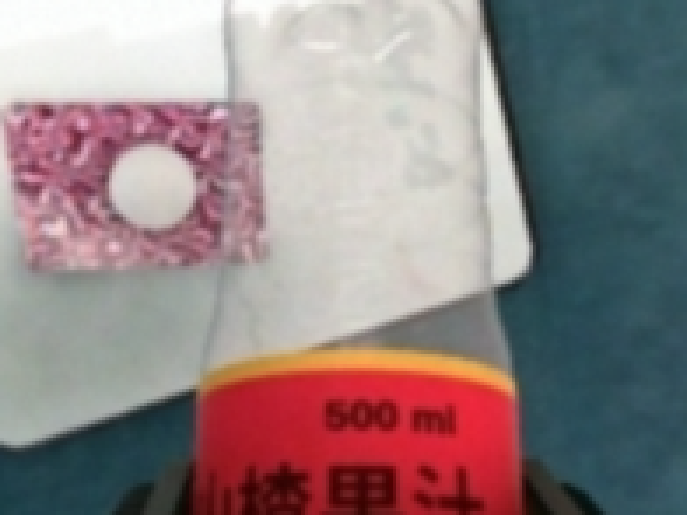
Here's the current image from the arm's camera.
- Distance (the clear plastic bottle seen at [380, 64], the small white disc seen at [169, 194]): 0.131 meters.
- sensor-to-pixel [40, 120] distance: 0.267 meters.
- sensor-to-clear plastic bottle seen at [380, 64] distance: 0.158 meters.
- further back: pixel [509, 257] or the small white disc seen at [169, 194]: Pixel [509, 257].
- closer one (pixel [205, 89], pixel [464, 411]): Pixel [464, 411].
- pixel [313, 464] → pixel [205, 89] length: 0.181 meters.
